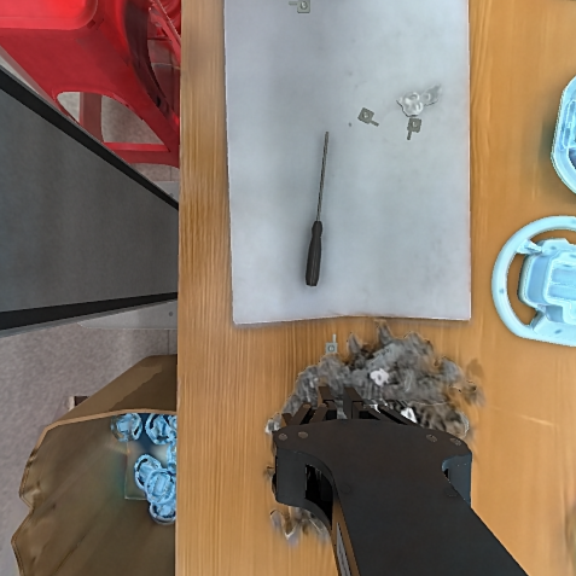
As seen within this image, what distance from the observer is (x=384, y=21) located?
19.3 centimetres

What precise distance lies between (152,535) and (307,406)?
106.8 cm

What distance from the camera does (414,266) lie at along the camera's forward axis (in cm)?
20.1

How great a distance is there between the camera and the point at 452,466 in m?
0.11

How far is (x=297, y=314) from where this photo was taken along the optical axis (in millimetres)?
198

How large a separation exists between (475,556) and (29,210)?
346 mm

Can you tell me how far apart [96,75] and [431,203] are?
2.360ft

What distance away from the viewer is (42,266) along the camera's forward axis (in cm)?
22.6

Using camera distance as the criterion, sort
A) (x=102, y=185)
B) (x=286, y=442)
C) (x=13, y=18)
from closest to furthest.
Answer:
1. (x=286, y=442)
2. (x=102, y=185)
3. (x=13, y=18)

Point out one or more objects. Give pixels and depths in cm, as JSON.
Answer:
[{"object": "light blue wheel-shaped component", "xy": [563, 268], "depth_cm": 20.4}]

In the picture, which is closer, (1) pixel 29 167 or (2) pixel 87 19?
(1) pixel 29 167

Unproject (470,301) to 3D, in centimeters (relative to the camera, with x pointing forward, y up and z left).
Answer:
(20.4, -1.0, -14.1)

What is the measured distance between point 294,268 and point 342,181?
0.253ft

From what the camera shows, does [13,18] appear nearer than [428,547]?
No

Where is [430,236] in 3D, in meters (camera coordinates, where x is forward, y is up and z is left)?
(0.200, 0.041, -0.110)

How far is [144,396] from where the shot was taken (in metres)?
0.56

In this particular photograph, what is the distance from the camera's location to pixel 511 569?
0.07 metres

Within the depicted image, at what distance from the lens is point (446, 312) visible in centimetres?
20.3
